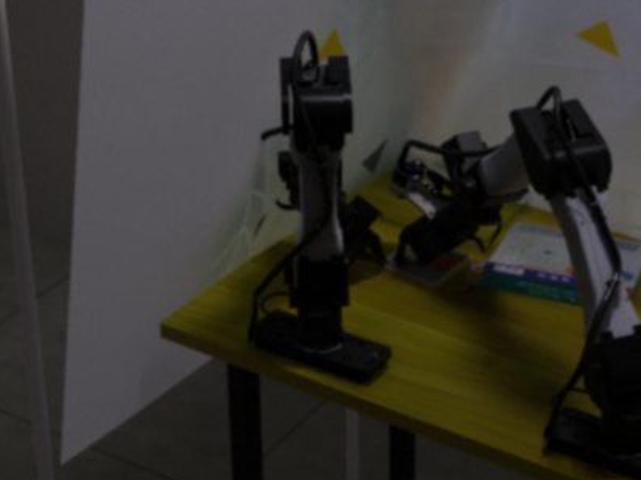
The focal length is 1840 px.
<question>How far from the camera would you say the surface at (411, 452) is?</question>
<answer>3.22 m</answer>
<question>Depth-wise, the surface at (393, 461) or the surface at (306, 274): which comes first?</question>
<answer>the surface at (306, 274)</answer>
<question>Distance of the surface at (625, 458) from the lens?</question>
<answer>2.31 m</answer>
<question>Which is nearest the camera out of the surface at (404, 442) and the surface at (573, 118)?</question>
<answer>the surface at (573, 118)</answer>
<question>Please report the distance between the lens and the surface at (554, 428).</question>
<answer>2.38 m</answer>
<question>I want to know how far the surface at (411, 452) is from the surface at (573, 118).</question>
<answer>1.03 m</answer>
